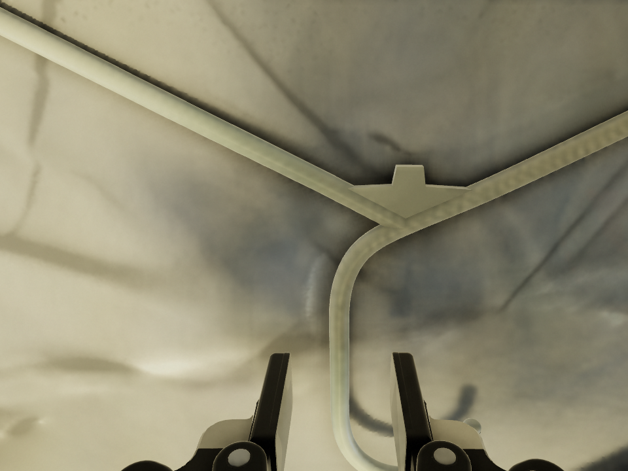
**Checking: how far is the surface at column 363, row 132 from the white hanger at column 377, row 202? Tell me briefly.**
About 2.2 cm, straight-line.

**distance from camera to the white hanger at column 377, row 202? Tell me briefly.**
It's 14.4 cm away.

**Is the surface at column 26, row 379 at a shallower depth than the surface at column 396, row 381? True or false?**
False.

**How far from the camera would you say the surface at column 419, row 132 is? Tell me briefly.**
Close to 14.2 cm.

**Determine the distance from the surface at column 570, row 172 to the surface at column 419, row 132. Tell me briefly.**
Estimated: 4.9 cm.

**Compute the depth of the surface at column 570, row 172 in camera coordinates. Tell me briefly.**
It's 14.3 cm away.

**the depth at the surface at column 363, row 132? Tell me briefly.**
14.5 cm, roughly.

